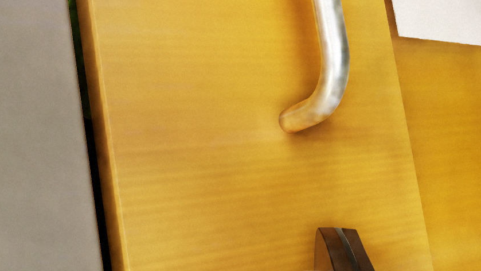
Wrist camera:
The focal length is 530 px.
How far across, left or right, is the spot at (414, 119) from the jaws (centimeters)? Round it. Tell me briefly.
Probably 5 cm right.

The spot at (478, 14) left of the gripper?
nope

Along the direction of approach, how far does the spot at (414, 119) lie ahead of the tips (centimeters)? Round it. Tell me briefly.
About 9 cm, forward only.

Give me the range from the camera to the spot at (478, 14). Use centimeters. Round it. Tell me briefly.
Looks like 27 cm.

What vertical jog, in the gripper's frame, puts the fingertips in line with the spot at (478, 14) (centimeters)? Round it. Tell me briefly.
Moving 8 cm up aligns it.

